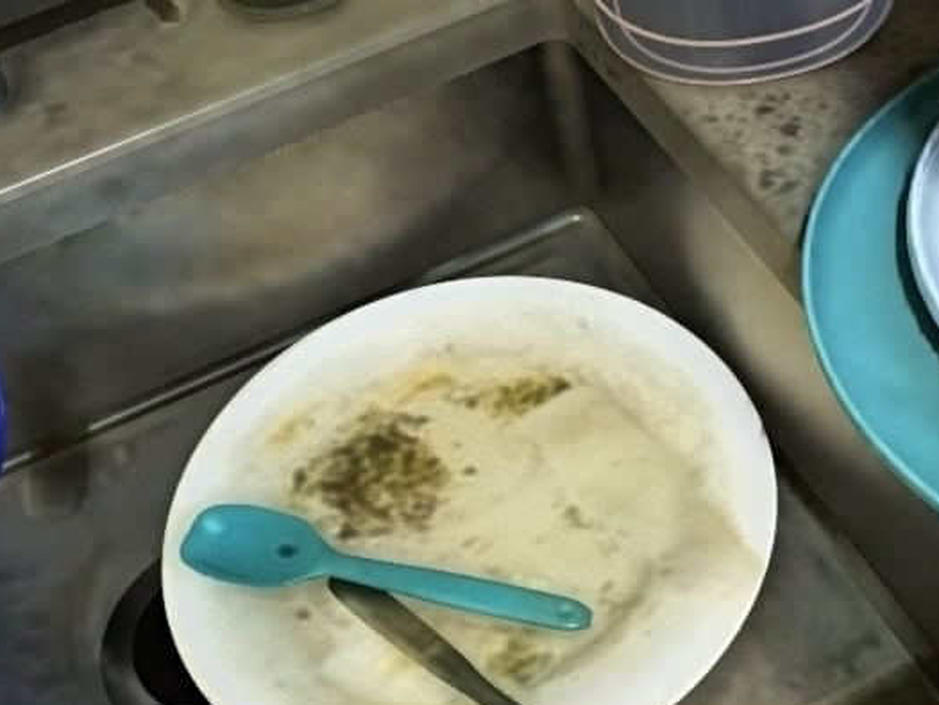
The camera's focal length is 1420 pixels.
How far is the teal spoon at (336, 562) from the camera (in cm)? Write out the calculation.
Real size ≈ 18.7 cm
Edges: (188, 533), (591, 614)
Size in the image = √((591 - 188)² + (614 - 533)²) = 411 px
Depth = focal length × real size / size in the image = 1420 × 18.7 / 411 = 64.6 cm
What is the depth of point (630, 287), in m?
0.731
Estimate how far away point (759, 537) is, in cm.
59.2
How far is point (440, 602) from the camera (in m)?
0.604
